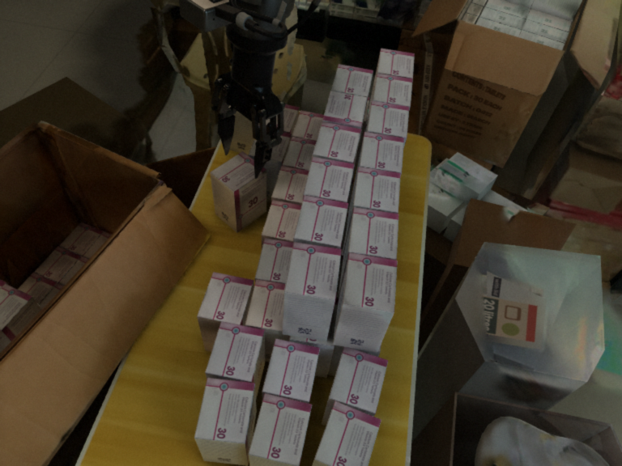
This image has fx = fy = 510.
[request] Estimate the distance from the camera to the medicine box at <237, 180>.
[reply] 701 mm
[request] Measure the spot at <596, 341> to the medicine box at <237, 180>, straight line.
[reply] 591 mm
[request] What distance is the spot at <610, 183> from the camera at?
[reply] 1214 mm
[request] Say whether the spot at <348, 425> sits closer to the lens than the spot at <596, 341> does.
[reply] yes
[request] Of the spot at <355, 429> and the spot at <474, 150>, is the latter farther from the camera?
[reply] yes
